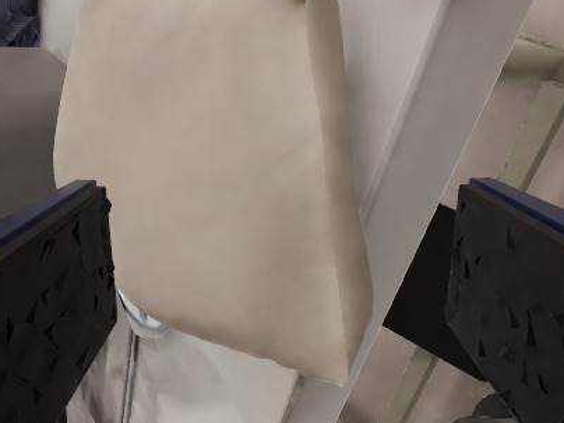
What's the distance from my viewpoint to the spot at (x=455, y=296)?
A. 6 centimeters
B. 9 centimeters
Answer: B
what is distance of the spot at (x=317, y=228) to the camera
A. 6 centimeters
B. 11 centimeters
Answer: B
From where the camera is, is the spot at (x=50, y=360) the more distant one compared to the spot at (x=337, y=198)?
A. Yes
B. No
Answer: B
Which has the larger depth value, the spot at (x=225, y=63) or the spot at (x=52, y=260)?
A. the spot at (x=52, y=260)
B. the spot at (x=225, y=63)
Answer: B
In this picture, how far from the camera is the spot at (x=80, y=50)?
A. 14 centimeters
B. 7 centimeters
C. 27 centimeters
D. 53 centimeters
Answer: A
